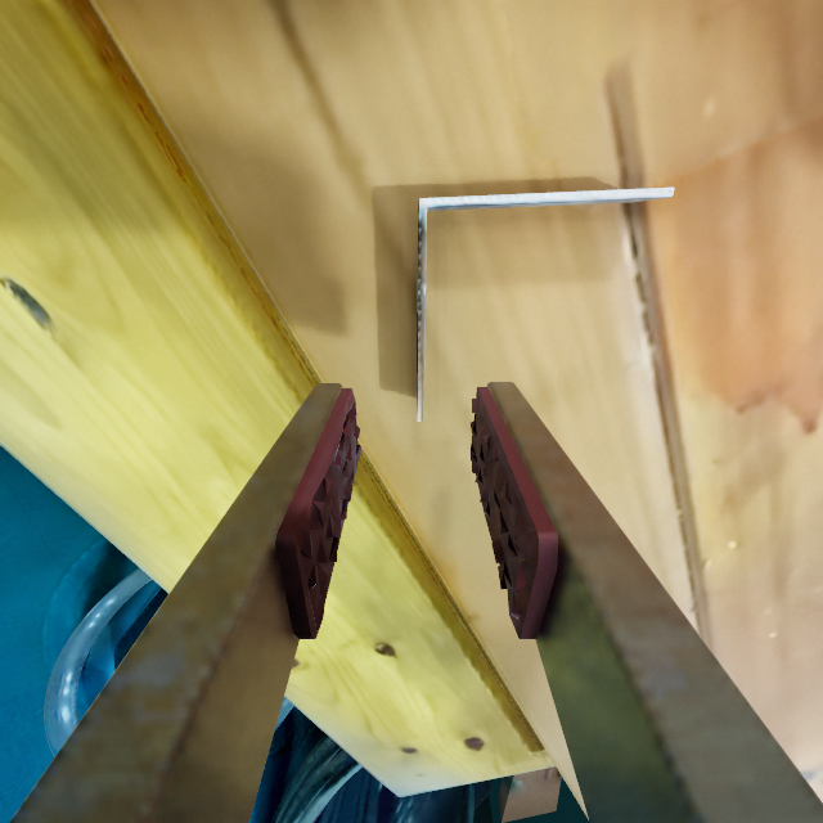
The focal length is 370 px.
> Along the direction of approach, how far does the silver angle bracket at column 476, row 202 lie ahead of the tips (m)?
Roughly 0.039 meters ahead of the tips.
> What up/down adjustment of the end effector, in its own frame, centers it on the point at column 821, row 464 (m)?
The up/down move of the end effector in its own frame that lines it up with the point at column 821, row 464 is 0.050 meters down.
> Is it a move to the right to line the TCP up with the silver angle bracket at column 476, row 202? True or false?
true
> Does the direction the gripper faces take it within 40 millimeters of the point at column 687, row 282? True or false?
false
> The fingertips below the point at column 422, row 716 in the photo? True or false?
False.
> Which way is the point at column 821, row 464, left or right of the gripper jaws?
Right!
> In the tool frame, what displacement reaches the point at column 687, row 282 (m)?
You'd move 0.088 meters right, 0.020 meters up and 0.058 meters forward.
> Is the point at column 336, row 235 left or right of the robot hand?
The point at column 336, row 235? left.
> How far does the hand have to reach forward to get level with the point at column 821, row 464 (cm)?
Roughly 5.8 centimeters.
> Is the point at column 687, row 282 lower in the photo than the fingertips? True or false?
False.
